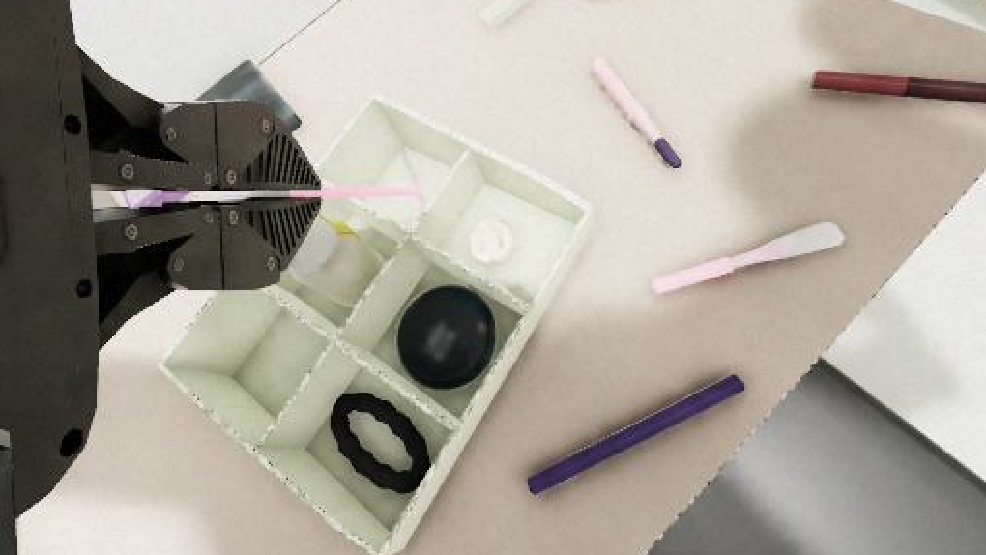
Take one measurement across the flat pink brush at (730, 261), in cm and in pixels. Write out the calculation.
True size ~ 11.0 cm
Edges: (651, 284), (840, 231)
Size in pixels = sqrt((840 - 651)**2 + (284 - 231)**2) = 196 px
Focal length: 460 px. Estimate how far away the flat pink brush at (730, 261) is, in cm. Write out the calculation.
Depth = focal length * true size / size in pixels = 460 * 11.0 / 196 = 25.8 cm
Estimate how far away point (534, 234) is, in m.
0.315
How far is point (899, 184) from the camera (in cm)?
27.1
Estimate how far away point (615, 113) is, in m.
0.344
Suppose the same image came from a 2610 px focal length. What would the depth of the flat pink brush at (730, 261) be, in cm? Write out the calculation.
Depth = focal length * true size / size in pixels = 2610 * 11.0 / 196 = 146.5 cm
